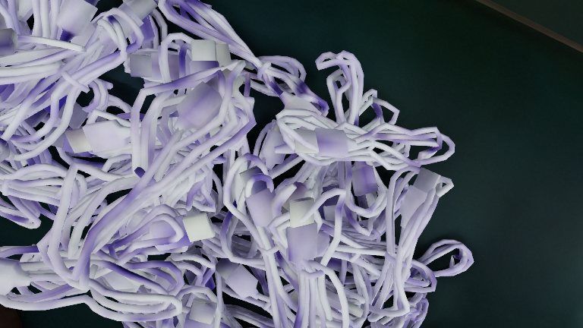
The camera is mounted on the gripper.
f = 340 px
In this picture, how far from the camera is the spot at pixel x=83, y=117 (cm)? The depth is 17.3cm.
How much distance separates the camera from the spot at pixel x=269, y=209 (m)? 0.157m from the camera.
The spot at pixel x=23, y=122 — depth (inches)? Its depth is about 7.0in.
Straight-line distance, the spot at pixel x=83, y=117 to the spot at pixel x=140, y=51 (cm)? Looks like 4.7cm.
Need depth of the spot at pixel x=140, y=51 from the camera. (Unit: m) 0.187m or so.
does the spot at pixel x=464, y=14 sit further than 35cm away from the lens no
